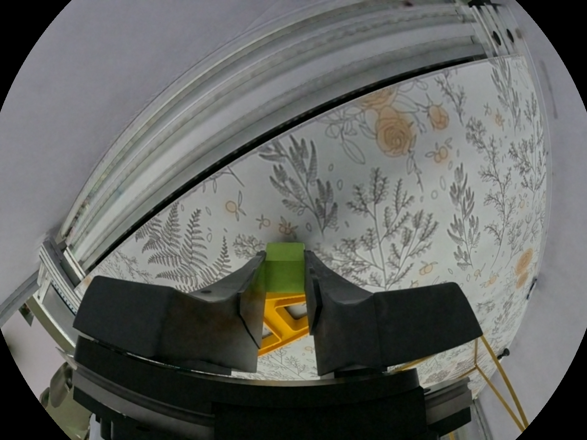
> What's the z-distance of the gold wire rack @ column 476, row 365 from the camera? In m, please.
0.244
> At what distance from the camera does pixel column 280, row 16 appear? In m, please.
0.126
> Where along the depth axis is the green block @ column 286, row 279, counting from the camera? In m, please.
0.132
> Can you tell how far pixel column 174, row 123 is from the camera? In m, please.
0.145
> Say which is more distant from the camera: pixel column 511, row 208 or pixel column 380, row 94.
pixel column 511, row 208
